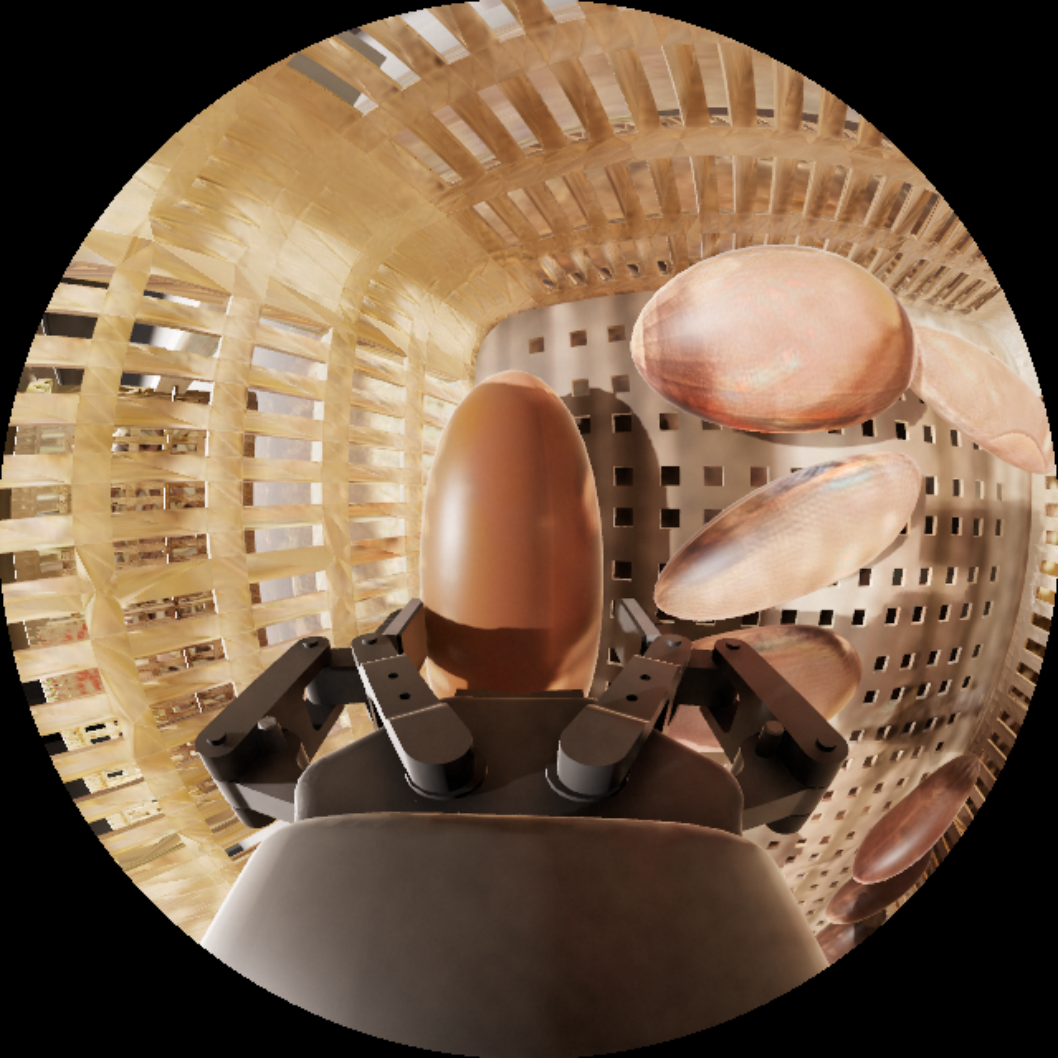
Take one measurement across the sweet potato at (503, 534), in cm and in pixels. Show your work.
True size ≈ 6.7 cm
Edge pixels: (421, 534), (601, 534)
Size in pixels = 601 - 421 = 180 px
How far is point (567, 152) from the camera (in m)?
0.064
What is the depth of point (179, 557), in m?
0.232
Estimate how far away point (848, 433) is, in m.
0.110
